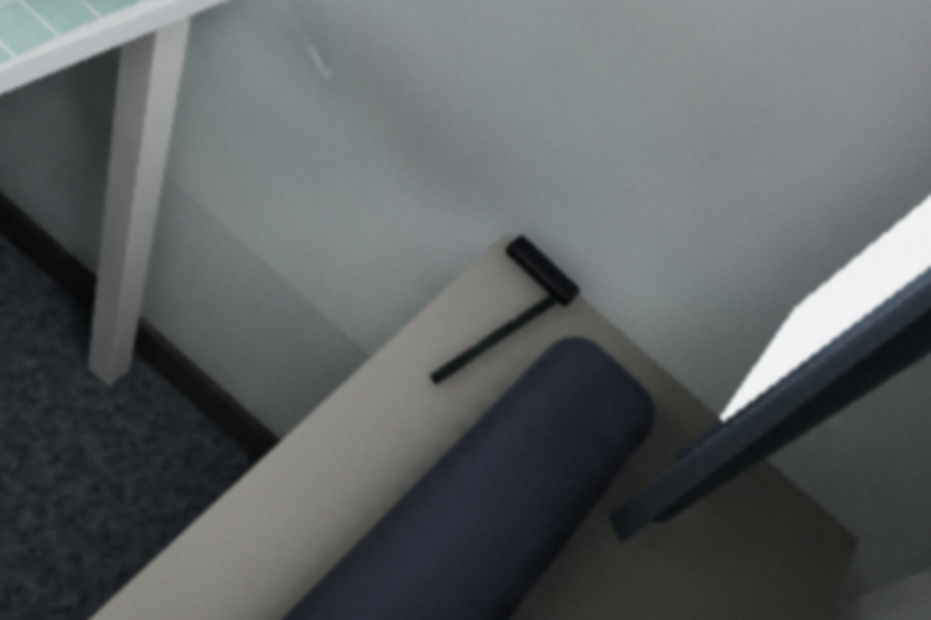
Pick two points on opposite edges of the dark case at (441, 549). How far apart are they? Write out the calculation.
True size ≈ 10.3 cm
Endpoints: (393, 504), (513, 617)
Size in the image = √((513 − 393)² + (617 − 504)²) = 165 px
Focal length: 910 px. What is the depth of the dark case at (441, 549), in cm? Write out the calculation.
Distance = focal length × true size / size in the image = 910 × 10.3 / 165 = 56.8 cm
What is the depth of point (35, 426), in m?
1.247
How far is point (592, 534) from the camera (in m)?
0.708
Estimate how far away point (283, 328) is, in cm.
113.2
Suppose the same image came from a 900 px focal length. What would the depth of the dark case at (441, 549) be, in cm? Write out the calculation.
Distance = focal length × true size / size in the image = 900 × 10.3 / 165 = 56.2 cm
